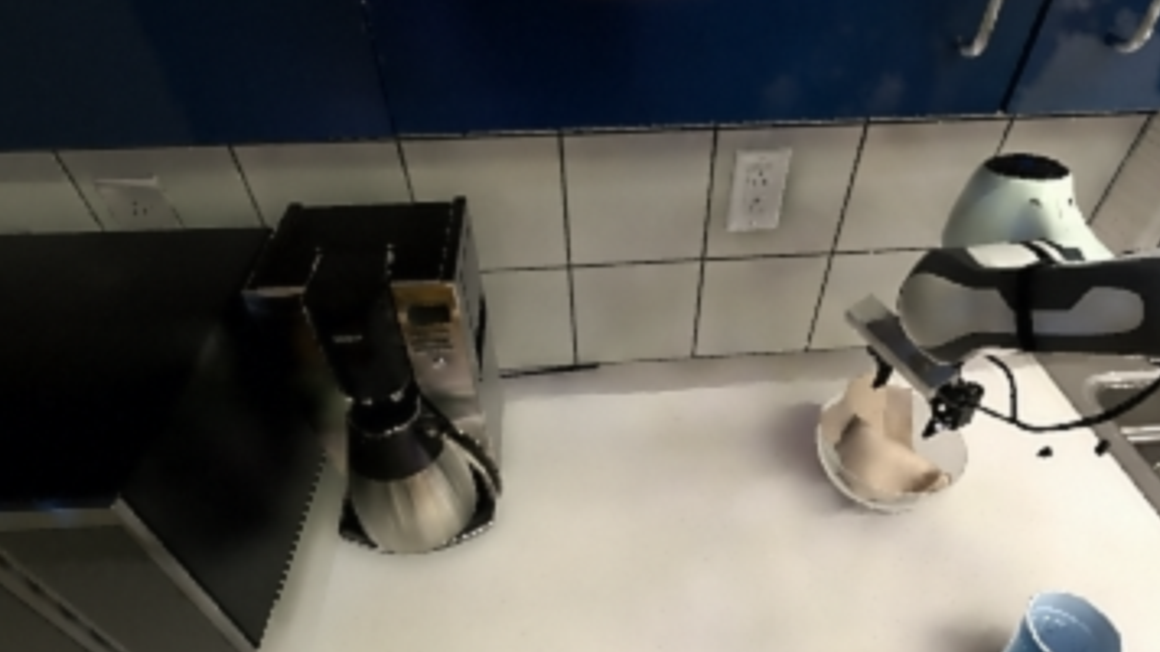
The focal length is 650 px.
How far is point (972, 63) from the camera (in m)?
0.452
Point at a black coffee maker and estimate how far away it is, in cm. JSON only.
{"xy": [412, 262], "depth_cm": 70.7}
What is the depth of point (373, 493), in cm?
77.3
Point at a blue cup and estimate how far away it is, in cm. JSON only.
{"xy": [1050, 627], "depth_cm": 73.4}
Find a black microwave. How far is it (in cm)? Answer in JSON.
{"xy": [27, 405], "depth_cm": 59.4}
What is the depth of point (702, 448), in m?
0.991
